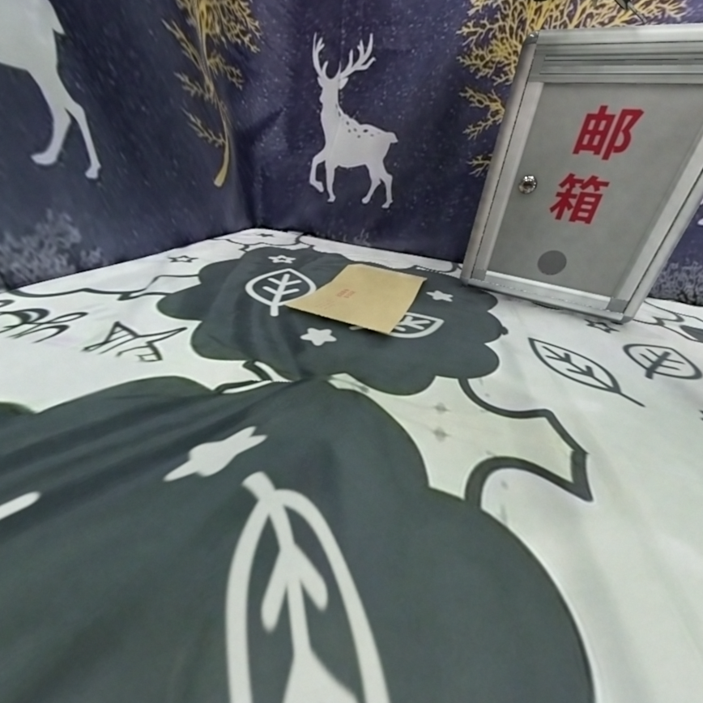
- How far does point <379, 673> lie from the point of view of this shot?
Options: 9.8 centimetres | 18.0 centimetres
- 9.8 centimetres
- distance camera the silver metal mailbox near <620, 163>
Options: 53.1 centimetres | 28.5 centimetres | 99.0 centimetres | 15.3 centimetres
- 28.5 centimetres
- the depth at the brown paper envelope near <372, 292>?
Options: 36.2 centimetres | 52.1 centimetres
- 36.2 centimetres
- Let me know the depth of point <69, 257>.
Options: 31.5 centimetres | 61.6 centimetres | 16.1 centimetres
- 31.5 centimetres
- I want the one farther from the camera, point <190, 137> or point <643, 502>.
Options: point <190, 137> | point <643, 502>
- point <190, 137>
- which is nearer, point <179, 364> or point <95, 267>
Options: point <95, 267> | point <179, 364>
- point <179, 364>
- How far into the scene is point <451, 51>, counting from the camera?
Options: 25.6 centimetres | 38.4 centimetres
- 38.4 centimetres
